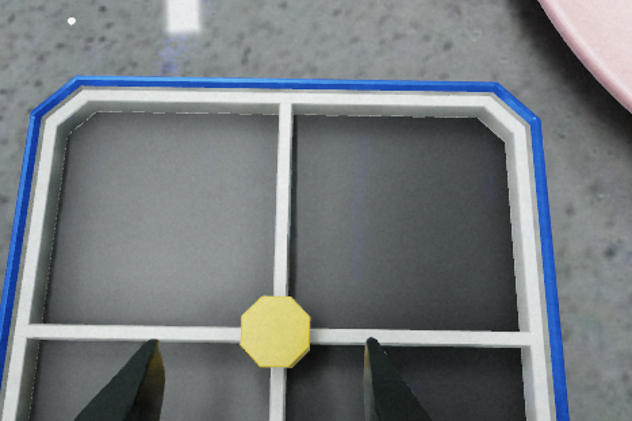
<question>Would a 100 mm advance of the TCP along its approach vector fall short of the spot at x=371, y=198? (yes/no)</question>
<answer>No.</answer>
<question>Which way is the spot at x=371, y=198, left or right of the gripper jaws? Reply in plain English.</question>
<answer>I'd say right.</answer>
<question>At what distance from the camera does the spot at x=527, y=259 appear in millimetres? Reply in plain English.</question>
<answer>135 mm, roughly.</answer>
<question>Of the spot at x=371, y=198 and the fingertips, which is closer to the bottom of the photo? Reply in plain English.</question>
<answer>The fingertips are nearer the bottom of the photo than the spot at x=371, y=198.</answer>
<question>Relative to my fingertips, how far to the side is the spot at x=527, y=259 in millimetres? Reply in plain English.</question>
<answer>About 55 mm to the right.</answer>
